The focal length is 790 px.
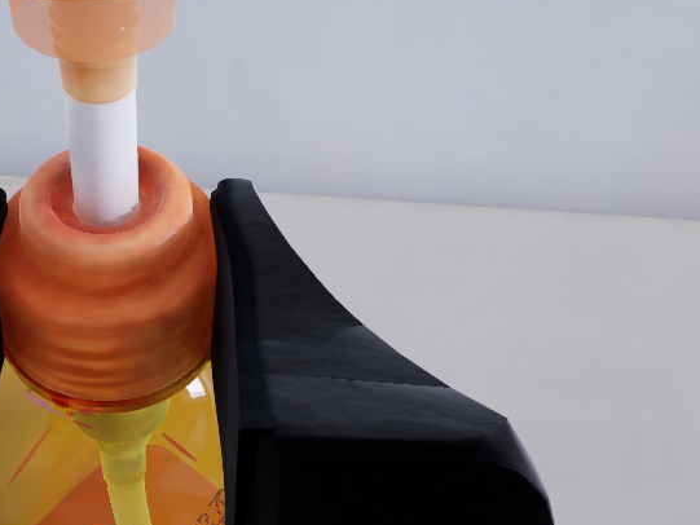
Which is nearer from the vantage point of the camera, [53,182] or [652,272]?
[53,182]

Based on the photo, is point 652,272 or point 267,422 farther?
point 652,272

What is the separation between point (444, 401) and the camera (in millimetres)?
73

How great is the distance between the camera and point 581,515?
0.392 m

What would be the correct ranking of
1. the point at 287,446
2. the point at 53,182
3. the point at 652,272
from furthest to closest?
1. the point at 652,272
2. the point at 53,182
3. the point at 287,446

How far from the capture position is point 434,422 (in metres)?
0.067

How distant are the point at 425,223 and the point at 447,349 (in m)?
0.081

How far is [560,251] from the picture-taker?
480 mm

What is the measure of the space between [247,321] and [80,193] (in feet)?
0.115

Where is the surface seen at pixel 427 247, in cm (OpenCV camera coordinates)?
(4.1, -1.0, 46.5)

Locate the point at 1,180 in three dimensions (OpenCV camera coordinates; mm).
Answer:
(-206, -46, 442)

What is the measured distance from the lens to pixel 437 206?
1.592 ft

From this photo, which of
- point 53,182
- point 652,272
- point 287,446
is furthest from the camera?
point 652,272

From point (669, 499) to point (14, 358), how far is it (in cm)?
35.2

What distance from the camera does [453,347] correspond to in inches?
16.94

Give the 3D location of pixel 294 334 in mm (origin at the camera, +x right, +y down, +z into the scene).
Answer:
(-6, 7, 83)

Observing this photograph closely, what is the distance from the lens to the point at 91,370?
0.110 meters

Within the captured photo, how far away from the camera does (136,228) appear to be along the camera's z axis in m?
0.104

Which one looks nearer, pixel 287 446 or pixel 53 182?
pixel 287 446

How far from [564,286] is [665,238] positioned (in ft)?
0.248

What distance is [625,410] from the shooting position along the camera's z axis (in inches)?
16.81

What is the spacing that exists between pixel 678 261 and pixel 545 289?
0.267ft
